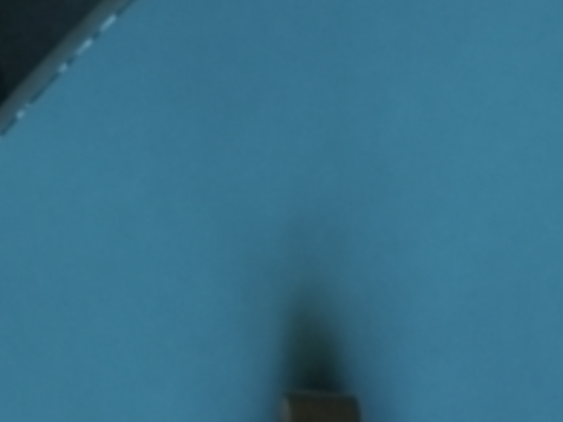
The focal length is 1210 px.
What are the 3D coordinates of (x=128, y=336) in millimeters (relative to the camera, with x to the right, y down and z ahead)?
(-28, 23, 223)

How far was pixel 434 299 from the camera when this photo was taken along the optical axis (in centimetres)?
22.0

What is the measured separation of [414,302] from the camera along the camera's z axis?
221 millimetres

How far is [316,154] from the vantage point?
21.8 cm

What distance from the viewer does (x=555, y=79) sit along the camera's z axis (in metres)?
0.21

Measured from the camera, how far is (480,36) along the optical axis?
21.5 cm

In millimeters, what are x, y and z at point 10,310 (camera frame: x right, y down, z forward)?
(-49, 18, 223)

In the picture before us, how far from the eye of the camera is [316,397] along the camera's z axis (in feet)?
0.70

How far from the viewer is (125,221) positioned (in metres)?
0.22

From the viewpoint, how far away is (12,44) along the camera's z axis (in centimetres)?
131.1

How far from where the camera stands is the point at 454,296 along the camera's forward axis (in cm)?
22.0
